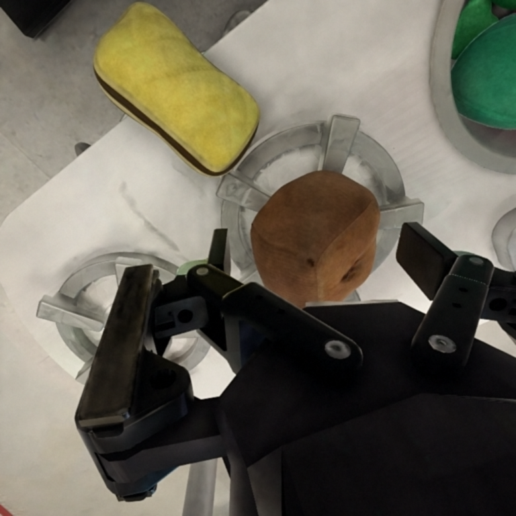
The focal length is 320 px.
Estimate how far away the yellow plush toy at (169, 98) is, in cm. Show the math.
Real size ≈ 4.7 cm
Endpoints: (144, 126), (207, 59)
Apparent size = √((207 - 144)² + (126 - 59)²) = 92 px
Distance = focal length × real size / apparent size = 320 × 4.7 / 92 = 16.3 cm
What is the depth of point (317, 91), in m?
0.197
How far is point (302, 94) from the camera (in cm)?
19.8
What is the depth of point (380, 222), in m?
0.212
